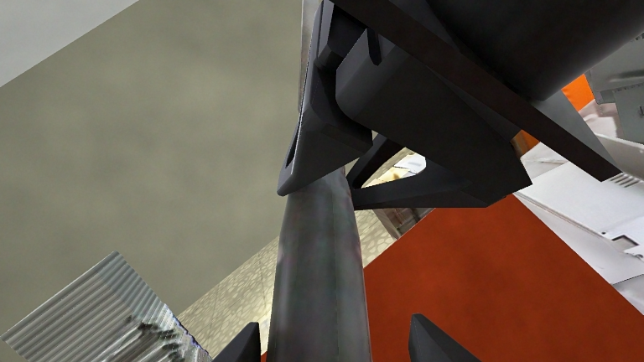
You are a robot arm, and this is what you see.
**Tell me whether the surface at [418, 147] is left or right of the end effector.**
Right.

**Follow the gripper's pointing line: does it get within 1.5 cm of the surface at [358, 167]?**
No.

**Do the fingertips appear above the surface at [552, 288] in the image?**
No.

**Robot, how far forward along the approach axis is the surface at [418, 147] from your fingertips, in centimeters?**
0.9 cm.

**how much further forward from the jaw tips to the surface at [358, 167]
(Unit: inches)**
3.0 in.

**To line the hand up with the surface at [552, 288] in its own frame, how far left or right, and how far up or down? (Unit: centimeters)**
Right 15.5 cm, down 6.1 cm.

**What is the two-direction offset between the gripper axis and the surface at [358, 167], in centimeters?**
Right 1.5 cm, up 3.3 cm.

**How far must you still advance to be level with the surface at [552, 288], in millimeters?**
100 mm.

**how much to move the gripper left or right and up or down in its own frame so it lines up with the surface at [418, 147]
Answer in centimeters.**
Right 2.3 cm, up 5.8 cm.

